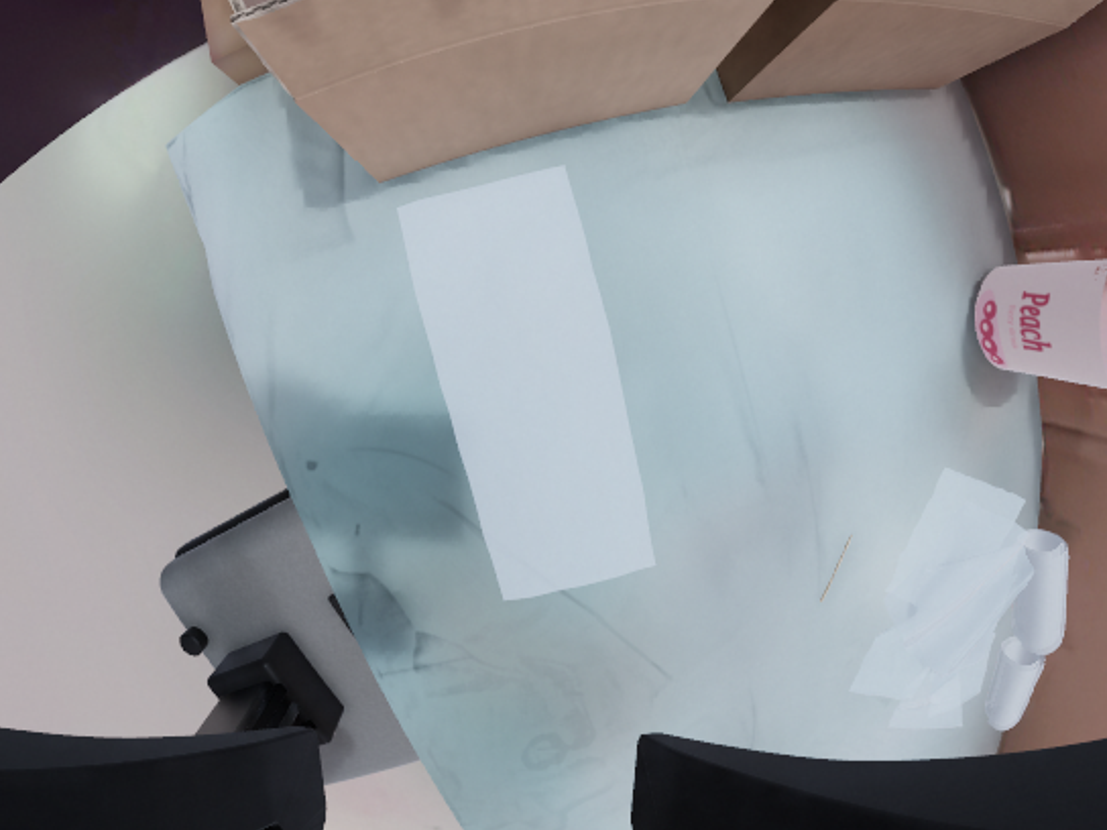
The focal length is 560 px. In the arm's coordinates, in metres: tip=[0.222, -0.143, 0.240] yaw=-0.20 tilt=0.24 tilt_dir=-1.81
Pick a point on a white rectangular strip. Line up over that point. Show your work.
White rectangular strip: at (560, 399)
Spot straight below the gripper: (505, 409)
Error right in the image ≈ 0.033 m
Error up in the image ≈ 0.007 m
Image right, in the arm's axes = (cos(yaw), sin(yaw)) = (cos(-0.20), sin(-0.20)) = (0.980, -0.199)
Image up, in the arm's axes = (-sin(yaw), cos(yaw)) = (0.199, 0.980)
Move = error right × image right + error up × image up = 0.033 × (0.980, -0.199) + 0.007 × (0.199, 0.980) = (0.034, 0.000) m
New position = tip + move = (0.222, -0.143) + (0.034, 0.000) = (0.256, -0.143) m
Length of the move = √(0.034² + 0.000²) = 0.034 m
Lined up to begin with (within 0.02 m)? 0.034 ≥ 0.02, so no
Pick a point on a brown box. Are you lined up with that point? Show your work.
Brown box: at (505, 78)
Spot straight below the gripper: (505, 409)
Error right in the image ≈ 0.001 m
Error up in the image ≈ 0.161 m
Image right, in the arm's axes = (cos(yaw), sin(yaw)) = (cos(-0.20), sin(-0.20)) = (0.980, -0.199)
Image up, in the arm's axes = (-sin(yaw), cos(yaw)) = (0.199, 0.980)
Move = error right × image right + error up × image up = 0.001 × (0.980, -0.199) + 0.161 × (0.199, 0.980) = (0.033, 0.158) m
New position = tip + move = (0.222, -0.143) + (0.033, 0.158) = (0.255, 0.015) m
Length of the move = √(0.033² + 0.158²) = 0.161 m
Lined up (within 0.02 m)? 0.161 ≥ 0.02, so no
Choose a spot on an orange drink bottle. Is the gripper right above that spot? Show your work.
Orange drink bottle: at (1049, 326)
Spot straight below the gripper: (505, 409)
Error right in the image ≈ 0.355 m
Error up in the image ≈ 0.066 m
Image right, in the arm's axes = (cos(yaw), sin(yaw)) = (cos(-0.20), sin(-0.20)) = (0.980, -0.199)
Image up, in the arm's axes = (-sin(yaw), cos(yaw)) = (0.199, 0.980)
Move = error right × image right + error up × image up = 0.355 × (0.980, -0.199) + 0.066 × (0.199, 0.980) = (0.361, -0.006) m
New position = tip + move = (0.222, -0.143) + (0.361, -0.006) = (0.583, -0.149) m
Length of the move = √(0.361² + (-0.006)²) = 0.361 m
Lined up (within 0.02 m)? 0.361 ≥ 0.02, so no
